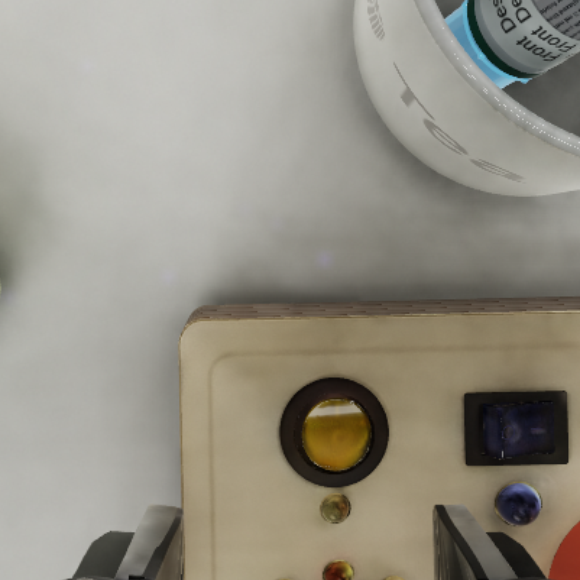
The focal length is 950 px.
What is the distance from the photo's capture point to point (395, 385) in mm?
204

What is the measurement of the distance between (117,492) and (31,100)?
3.86 inches

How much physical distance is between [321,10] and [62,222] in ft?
0.268

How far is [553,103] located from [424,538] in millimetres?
103

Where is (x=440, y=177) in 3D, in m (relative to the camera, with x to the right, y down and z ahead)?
(0.037, -0.028, 0.231)

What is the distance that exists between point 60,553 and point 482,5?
0.530ft

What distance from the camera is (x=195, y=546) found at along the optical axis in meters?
0.207

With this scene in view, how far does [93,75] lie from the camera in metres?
0.230

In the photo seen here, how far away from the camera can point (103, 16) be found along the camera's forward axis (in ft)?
0.749

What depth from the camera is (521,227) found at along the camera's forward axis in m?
0.232

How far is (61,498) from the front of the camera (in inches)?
9.35

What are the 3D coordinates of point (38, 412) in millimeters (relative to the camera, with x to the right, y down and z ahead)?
(-61, 30, 236)

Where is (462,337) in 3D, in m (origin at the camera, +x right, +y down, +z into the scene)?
(0.036, 0.010, 0.204)

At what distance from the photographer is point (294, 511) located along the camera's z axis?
0.206 metres

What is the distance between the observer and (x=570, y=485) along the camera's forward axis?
0.675 ft

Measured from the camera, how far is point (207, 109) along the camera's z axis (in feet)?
0.755

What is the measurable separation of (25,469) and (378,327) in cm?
9.6
